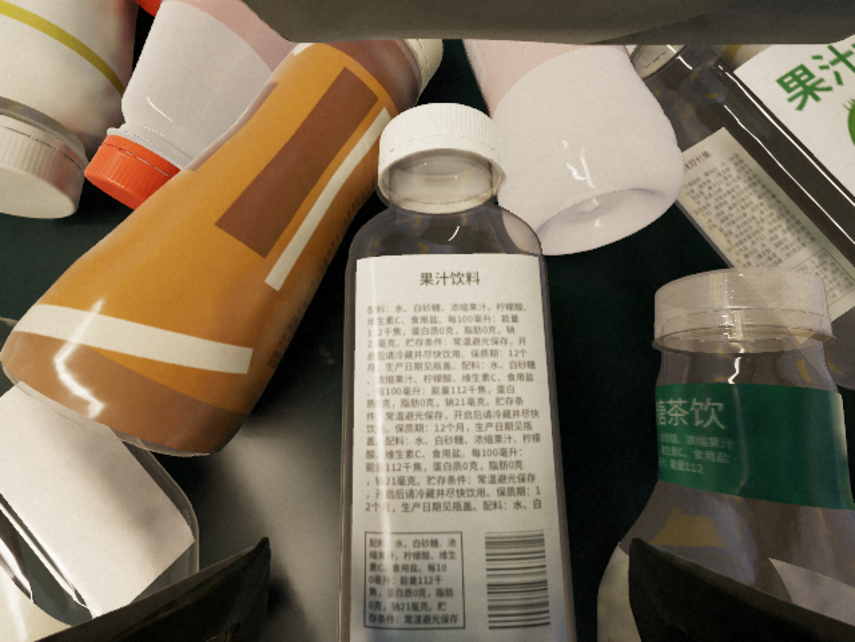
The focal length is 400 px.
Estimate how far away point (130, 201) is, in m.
0.135
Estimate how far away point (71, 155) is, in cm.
14.1
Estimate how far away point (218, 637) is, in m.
0.071
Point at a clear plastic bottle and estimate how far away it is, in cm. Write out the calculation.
Position in the image: (461, 403)
Endpoints: (342, 395), (557, 395)
Size in pixels = 557 - 342 = 215 px
Actual size ~ 5.1 cm
Distance from the camera = focal length * actual size / size in pixels = 400 * 5.1 / 215 = 9.5 cm
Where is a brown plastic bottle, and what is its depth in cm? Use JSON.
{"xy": [144, 369], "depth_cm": 9.3}
